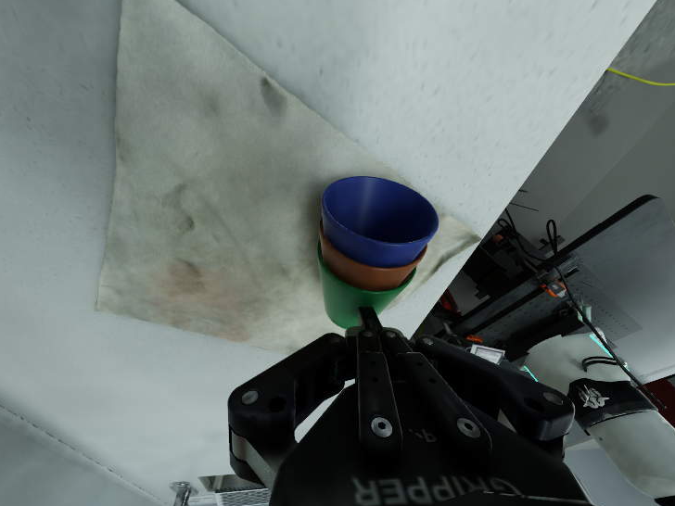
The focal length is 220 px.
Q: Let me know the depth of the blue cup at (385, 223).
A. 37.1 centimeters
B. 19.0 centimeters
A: B
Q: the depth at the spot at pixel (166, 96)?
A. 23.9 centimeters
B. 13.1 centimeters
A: B
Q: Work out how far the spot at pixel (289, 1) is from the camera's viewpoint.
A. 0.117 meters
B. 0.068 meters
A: A
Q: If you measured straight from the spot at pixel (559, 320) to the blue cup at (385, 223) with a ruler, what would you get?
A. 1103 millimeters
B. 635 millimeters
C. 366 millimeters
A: B
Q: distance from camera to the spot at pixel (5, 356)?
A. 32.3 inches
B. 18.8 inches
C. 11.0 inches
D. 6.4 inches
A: C
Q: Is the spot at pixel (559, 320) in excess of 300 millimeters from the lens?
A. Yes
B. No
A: A
